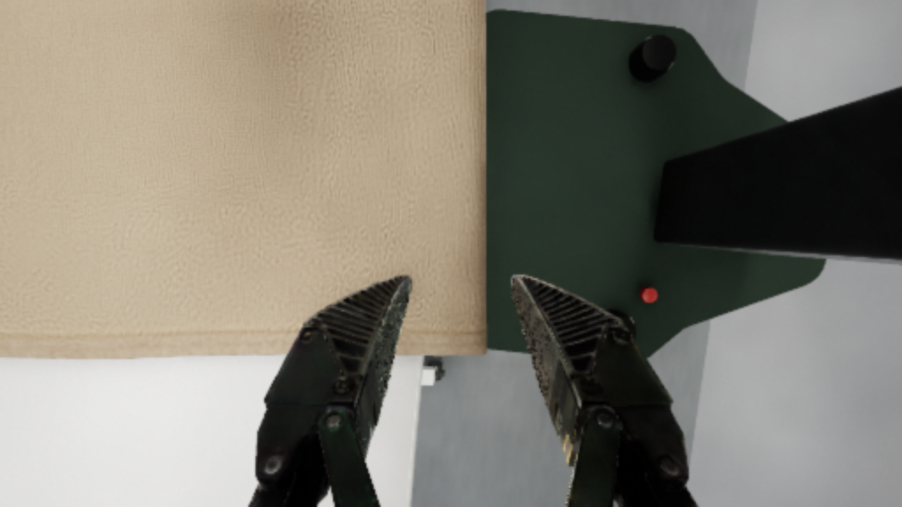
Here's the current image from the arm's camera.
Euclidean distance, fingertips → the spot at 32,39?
Approx. 24.7 cm
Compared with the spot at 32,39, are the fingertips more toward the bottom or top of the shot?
Bottom
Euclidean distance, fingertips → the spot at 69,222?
Approx. 20.6 cm
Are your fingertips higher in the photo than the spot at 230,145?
No
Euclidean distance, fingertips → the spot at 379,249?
Approx. 4.7 cm
